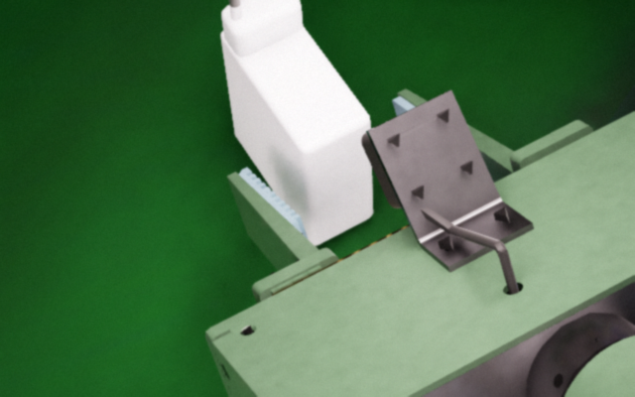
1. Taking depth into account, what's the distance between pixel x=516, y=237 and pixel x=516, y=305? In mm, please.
32
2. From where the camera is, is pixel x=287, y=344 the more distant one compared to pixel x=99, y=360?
no
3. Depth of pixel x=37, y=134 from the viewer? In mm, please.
652
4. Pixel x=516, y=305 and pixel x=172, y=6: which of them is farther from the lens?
pixel x=172, y=6
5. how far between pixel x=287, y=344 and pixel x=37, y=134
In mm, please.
215
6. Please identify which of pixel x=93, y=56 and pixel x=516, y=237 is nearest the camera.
pixel x=516, y=237
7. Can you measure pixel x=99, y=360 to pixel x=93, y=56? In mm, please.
130
